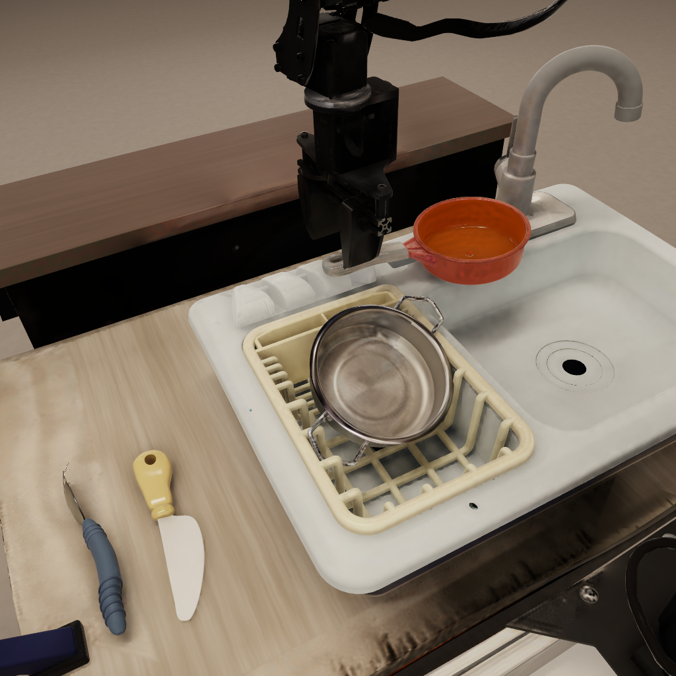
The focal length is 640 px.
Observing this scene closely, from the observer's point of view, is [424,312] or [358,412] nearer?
[358,412]

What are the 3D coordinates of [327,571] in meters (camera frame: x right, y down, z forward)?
(-0.005, 0.122, 0.333)

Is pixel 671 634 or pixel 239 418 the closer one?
pixel 671 634

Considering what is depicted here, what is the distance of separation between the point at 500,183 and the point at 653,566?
0.325 metres

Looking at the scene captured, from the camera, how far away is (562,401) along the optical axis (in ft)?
1.601

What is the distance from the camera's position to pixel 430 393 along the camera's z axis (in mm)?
453

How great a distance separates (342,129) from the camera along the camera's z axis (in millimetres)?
379

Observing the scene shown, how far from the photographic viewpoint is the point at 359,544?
1.123 feet

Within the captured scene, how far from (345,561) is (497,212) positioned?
0.330 metres

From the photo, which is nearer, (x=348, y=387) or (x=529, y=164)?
(x=348, y=387)

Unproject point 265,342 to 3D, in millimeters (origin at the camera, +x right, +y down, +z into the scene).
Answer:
(-53, 3, 465)

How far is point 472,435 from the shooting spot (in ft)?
1.416

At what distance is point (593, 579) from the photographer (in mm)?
381

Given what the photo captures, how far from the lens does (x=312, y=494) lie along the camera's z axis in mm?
367

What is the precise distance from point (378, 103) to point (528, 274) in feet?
0.791

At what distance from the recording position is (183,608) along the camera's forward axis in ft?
1.321

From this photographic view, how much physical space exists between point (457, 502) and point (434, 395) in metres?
0.103

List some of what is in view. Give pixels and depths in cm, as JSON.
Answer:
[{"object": "yellow dish rack", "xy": [290, 354], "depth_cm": 46.3}, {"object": "knife", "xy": [155, 494], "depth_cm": 45.4}, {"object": "silver metal pot", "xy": [396, 385], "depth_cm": 45.1}, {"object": "blue handled fork", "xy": [92, 534], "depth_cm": 42.3}, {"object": "orange kitchen utensil", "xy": [473, 237], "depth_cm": 54.6}]
